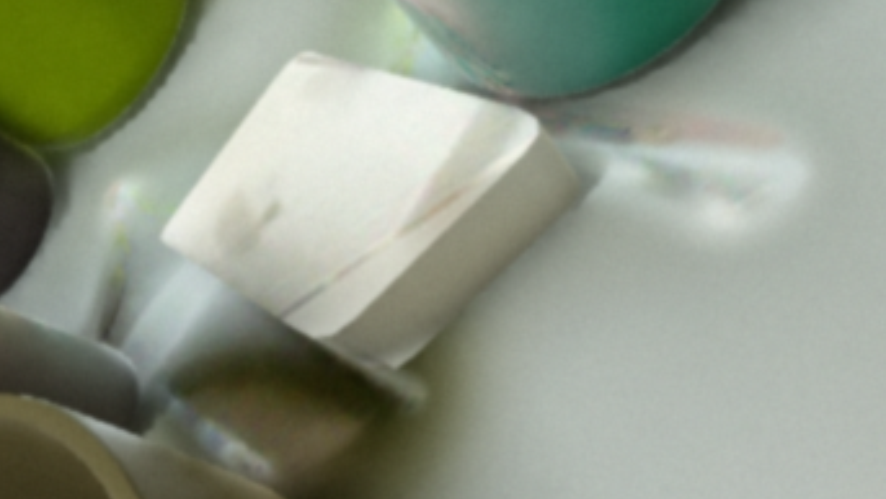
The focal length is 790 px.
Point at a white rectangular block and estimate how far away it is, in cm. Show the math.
Location: (388, 192)
Endpoints: (289, 323), (459, 93)
Size in the image = √((459 − 289)² + (323 − 93)²) = 286 px
Real size ≈ 5.2 cm
Distance from the camera = focal length × real size ÷ size in the image = 790 × 5.2 ÷ 286 = 14.4 cm
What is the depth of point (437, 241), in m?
0.136
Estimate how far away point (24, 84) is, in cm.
21.8
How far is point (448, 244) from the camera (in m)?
0.138
